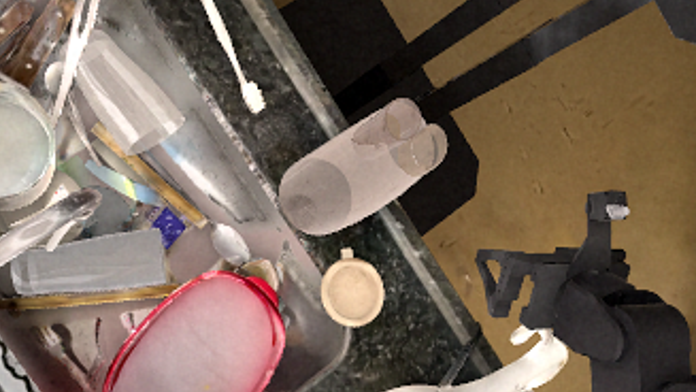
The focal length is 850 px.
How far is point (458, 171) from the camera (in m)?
2.031
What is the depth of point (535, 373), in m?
1.000
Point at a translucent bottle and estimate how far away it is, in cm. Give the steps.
Location: (362, 165)
Edges: (338, 134), (385, 205)
Size in pixels = sqrt((385 - 338)**2 + (205 - 134)**2) = 85 px
Physical size ~ 8.4 cm
Depth = focal length * physical size / size in pixels = 850 * 8.4 / 85 = 84.0 cm
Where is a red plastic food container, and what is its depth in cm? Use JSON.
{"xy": [164, 361], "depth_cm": 92.8}
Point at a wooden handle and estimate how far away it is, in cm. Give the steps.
Location: (156, 186)
Edges: (93, 126), (204, 224)
Size in pixels = sqrt((204 - 93)**2 + (224 - 126)**2) = 148 px
Physical size ~ 17.1 cm
Depth = focal length * physical size / size in pixels = 850 * 17.1 / 148 = 98.2 cm
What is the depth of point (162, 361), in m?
0.927
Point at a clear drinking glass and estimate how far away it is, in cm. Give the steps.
Location: (126, 96)
Edges: (84, 51), (160, 142)
Size in pixels = sqrt((160 - 84)**2 + (142 - 51)**2) = 119 px
Physical size ~ 13.5 cm
Depth = focal length * physical size / size in pixels = 850 * 13.5 / 119 = 96.4 cm
